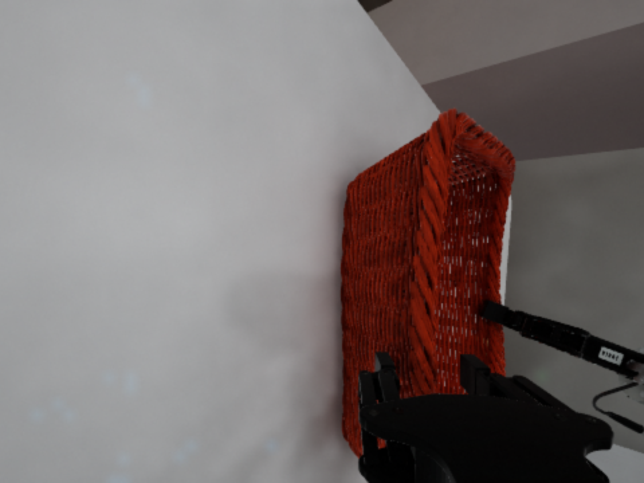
Of pixel (454, 116) and pixel (349, 252), the lower depth value goes to pixel (454, 116).
Of pixel (416, 456) and pixel (456, 239), the lower depth value goes to pixel (416, 456).
Of pixel (631, 267) and pixel (384, 283), the lower depth value goes to pixel (384, 283).
In this image, the depth of pixel (326, 330) is roughly 26 cm.
In the real scene, pixel (631, 267) and pixel (326, 330) are separated by 83 cm, point to point.
